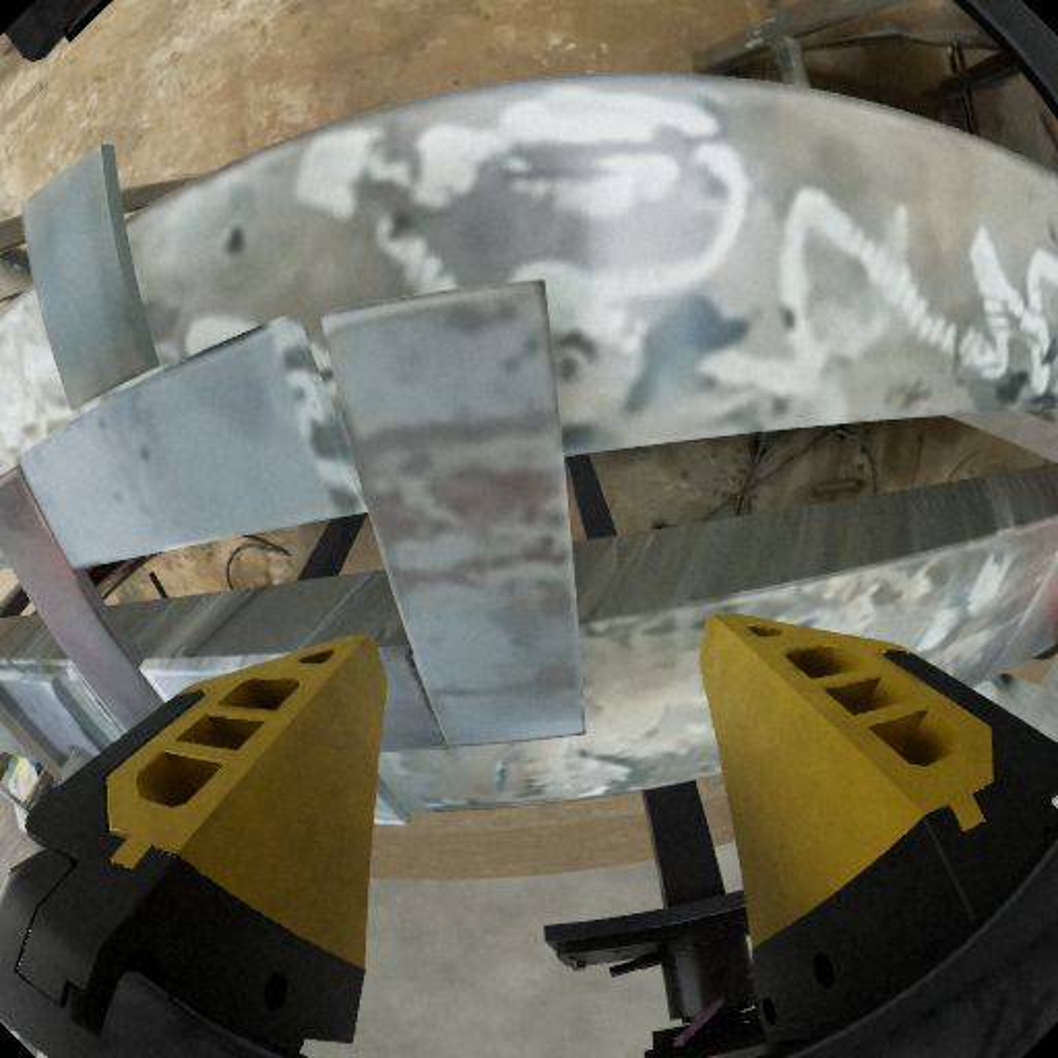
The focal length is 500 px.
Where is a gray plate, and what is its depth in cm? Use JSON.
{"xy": [484, 616], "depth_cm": 11.4}
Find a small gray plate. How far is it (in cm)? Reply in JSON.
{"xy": [104, 273], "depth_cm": 6.7}
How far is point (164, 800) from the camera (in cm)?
4.6
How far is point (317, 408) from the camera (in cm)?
8.7
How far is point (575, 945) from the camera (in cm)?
24.5
